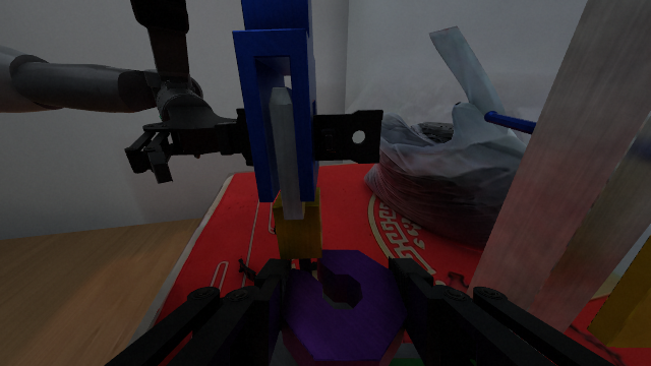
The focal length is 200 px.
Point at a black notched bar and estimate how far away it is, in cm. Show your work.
Location: (328, 131)
Edges: (348, 113), (348, 159)
Apparent size = 159 − 113 = 46 px
Real size ≈ 1.4 cm
Depth = focal length × real size / apparent size = 200 × 1.4 / 46 = 6.1 cm
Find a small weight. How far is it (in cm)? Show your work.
Location: (307, 316)
Edges: (280, 307), (405, 307)
Apparent size = 405 − 280 = 125 px
Real size ≈ 4.0 cm
Depth = focal length × real size / apparent size = 200 × 4.0 / 125 = 6.4 cm
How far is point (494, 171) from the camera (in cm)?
27.1
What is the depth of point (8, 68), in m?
0.26
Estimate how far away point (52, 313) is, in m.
1.05
